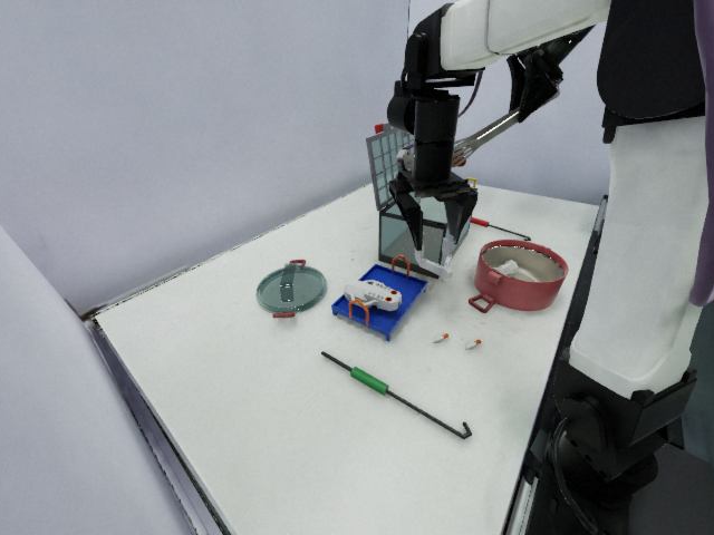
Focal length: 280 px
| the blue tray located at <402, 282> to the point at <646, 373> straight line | 0.383 m |
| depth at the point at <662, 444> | 0.259 m |
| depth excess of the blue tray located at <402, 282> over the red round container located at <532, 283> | 0.093 m |
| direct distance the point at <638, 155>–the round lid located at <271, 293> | 0.524 m |
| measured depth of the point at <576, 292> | 0.557 m |
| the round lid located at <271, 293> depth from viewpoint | 0.556 m |
